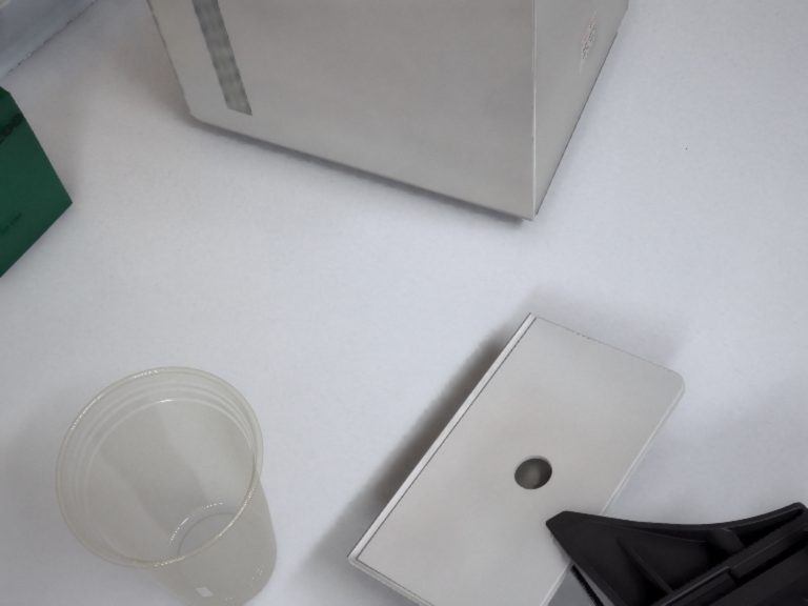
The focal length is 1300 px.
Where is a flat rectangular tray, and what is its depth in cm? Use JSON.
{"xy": [501, 356], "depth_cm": 71.1}
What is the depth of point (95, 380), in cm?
77.2
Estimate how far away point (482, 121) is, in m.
0.71
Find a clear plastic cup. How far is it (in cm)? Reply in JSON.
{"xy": [219, 561], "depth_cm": 61.6}
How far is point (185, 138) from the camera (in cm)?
85.2
